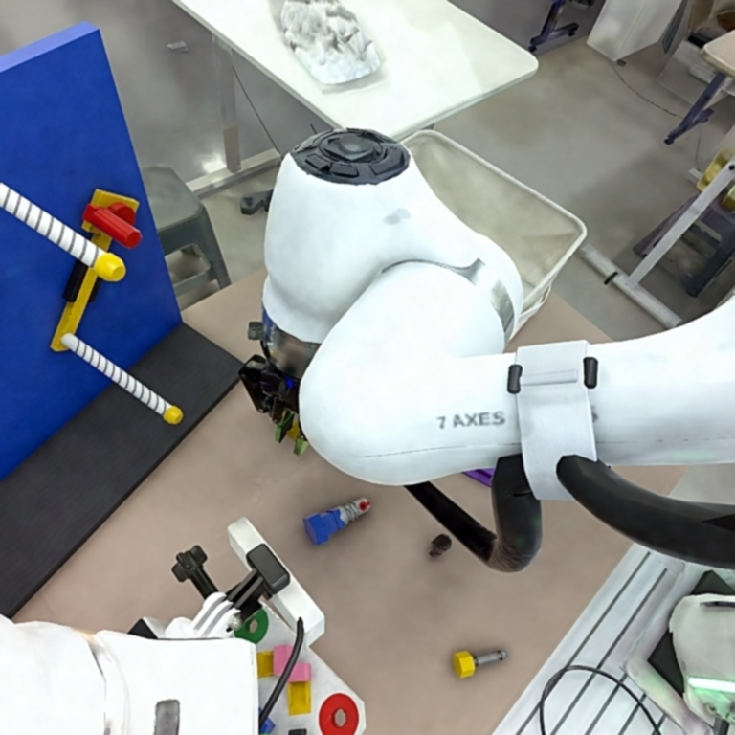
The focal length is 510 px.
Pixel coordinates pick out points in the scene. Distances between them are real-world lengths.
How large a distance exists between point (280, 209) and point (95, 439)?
409 mm

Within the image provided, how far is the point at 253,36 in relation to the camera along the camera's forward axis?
3.589 feet

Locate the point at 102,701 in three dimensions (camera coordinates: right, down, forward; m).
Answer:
(-0.102, 0.128, 0.196)

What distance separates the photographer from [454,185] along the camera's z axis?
78.0cm

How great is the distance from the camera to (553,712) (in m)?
0.633

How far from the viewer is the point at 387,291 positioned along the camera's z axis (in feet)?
0.935

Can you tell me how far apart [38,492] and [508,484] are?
0.515 m

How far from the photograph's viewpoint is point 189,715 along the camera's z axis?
0.206 m

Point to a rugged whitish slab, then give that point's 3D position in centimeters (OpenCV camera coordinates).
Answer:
(314, 31), at (-11.3, -71.4, 108.0)

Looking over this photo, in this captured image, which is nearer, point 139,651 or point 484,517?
point 139,651

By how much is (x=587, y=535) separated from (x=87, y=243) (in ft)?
1.955

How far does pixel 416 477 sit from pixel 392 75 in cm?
107.8

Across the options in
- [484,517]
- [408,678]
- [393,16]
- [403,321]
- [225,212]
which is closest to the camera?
[403,321]

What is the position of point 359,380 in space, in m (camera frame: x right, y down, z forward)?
(-0.004, 0.006, 0.242)

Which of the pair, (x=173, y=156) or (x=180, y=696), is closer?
(x=180, y=696)

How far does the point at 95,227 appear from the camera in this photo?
44.4 centimetres

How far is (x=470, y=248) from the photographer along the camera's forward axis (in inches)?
11.99

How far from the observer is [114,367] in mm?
476
